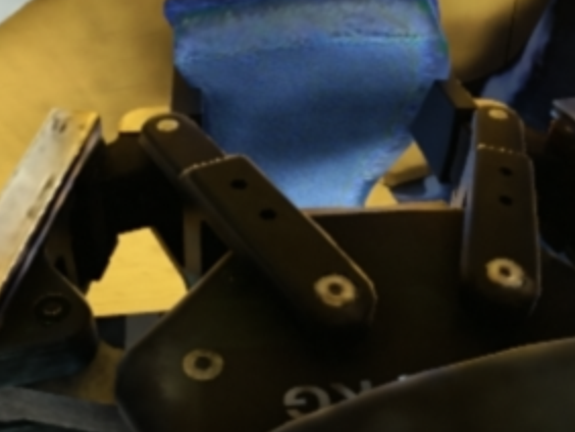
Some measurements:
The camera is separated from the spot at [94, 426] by 8.2 cm.
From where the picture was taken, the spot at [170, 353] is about 7.8 cm away.
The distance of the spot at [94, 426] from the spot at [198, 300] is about 2.5 cm.
